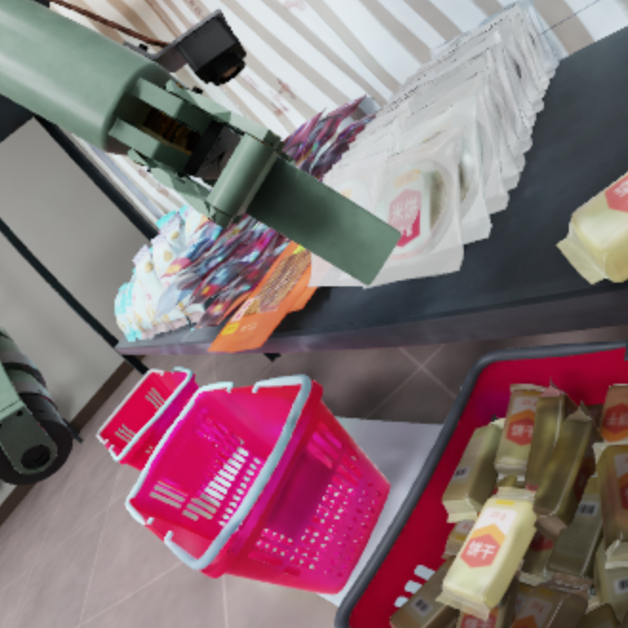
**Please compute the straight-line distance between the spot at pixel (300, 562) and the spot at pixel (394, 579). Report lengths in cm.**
37.8

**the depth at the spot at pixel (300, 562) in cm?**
61.2

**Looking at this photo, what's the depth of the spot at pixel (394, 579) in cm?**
28.8

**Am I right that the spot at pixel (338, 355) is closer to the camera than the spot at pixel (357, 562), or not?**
no

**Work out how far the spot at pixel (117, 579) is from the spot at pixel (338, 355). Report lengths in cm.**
92.4

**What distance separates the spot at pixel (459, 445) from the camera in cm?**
33.6

